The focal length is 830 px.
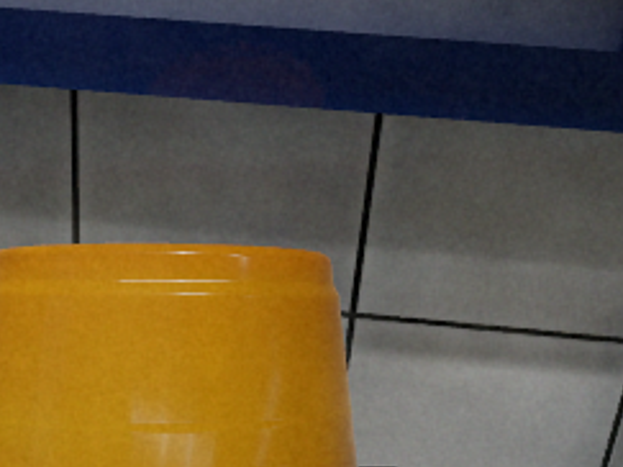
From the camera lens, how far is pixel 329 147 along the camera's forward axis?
21.91 inches

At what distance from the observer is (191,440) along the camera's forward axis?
0.349 ft

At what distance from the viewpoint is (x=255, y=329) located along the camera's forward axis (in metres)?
0.113

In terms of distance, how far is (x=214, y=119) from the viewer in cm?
54.9

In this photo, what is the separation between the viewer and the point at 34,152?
55.6 centimetres

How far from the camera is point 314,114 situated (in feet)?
1.800

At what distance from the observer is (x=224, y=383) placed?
110mm

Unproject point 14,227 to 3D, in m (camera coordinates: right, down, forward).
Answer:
(-0.215, -0.004, 0.575)

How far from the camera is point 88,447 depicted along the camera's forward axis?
105mm

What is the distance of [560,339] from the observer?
0.608 meters
